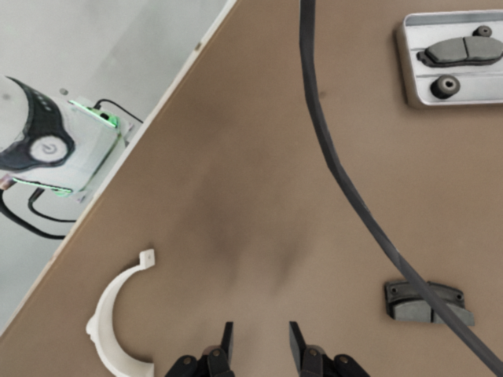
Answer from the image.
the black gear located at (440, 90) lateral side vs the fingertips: right
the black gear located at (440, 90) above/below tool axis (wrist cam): up by 27.3 cm
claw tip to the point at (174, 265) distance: 12.9 cm
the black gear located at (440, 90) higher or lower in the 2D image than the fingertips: higher
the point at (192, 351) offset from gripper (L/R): left by 8.1 cm
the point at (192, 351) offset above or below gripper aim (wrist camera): down by 5.5 cm
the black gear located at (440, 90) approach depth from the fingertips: 2.7 cm
